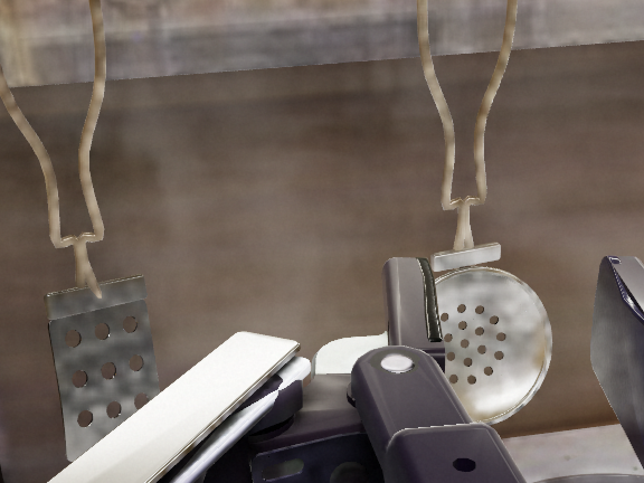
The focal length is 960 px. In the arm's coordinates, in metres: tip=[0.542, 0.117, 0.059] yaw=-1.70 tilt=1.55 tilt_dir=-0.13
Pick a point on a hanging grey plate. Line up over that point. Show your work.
Hanging grey plate: pixel (84, 314)
Spot straight below the gripper: below the picture
Gap right in the picture: about -0.094 m
Gap up in the picture: about 0.056 m
Picture right, in the arm's axes = (cos(yaw), sin(yaw)) = (cos(-1.70), sin(-1.70)) = (-0.129, -0.992)
Picture up, in the arm's axes = (-sin(yaw), cos(yaw)) = (0.992, -0.129)
Move = gap right * picture right + gap up * picture up = -0.094 * (-0.129, -0.992) + 0.056 * (0.992, -0.129) = (0.068, 0.086) m
New position = tip + move = (0.542, 0.117) + (0.068, 0.086) = (0.610, 0.203) m
Distance to move = sqrt(0.068^2 + 0.086^2) = 0.110 m
Lined up before the move (within 0.02 m)? 0.110 >= 0.02, so no
